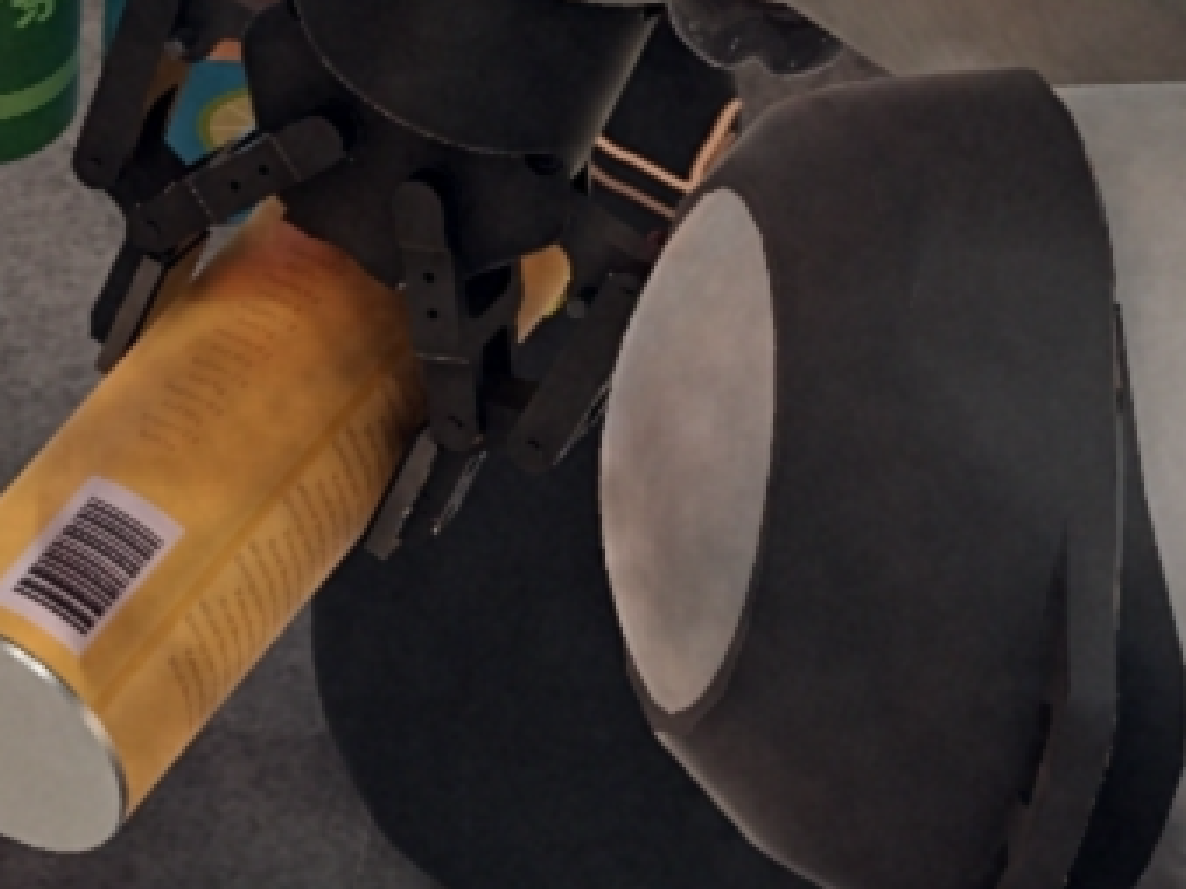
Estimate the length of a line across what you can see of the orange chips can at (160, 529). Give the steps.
Physical size ≈ 6.6 cm
Endpoints: (52, 441), (281, 629)
Size in the image = sqrt((281 - 52)^2 + (629 - 441)^2) = 296 px
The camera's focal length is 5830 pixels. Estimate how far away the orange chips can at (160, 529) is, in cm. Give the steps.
Depth = focal length * physical size / size in the image = 5830 * 6.6 / 296 = 130.0 cm
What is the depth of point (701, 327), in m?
0.723
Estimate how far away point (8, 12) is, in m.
1.521
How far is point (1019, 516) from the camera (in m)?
0.693
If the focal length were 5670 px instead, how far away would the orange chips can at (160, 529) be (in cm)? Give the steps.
Depth = focal length * physical size / size in the image = 5670 * 6.6 / 296 = 126.4 cm
